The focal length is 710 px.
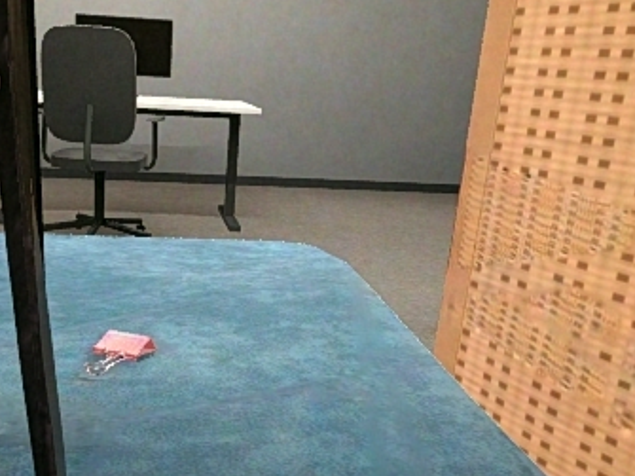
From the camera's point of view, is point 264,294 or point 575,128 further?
point 575,128

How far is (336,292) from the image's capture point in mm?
685

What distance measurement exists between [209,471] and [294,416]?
0.083 metres

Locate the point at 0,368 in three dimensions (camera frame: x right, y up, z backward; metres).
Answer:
(-0.209, -0.087, -0.447)

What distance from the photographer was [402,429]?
43.3 centimetres

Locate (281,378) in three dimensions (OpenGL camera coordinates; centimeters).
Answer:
(-2.5, -9.6, -48.4)

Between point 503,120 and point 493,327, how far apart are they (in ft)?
0.716

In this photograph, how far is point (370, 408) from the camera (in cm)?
45.5

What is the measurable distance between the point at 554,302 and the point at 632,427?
13.0 centimetres

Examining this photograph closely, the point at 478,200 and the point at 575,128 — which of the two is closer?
the point at 575,128

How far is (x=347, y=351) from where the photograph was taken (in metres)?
0.544

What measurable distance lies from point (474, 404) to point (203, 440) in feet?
0.612

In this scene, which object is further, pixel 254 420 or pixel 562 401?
pixel 562 401

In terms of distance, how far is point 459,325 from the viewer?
32.86 inches

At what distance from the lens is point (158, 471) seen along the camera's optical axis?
356 mm

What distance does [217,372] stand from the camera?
481 millimetres

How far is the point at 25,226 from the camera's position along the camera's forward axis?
20.3 cm

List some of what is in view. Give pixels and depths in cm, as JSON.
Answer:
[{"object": "pink binder clip", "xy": [122, 347], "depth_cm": 48.8}]
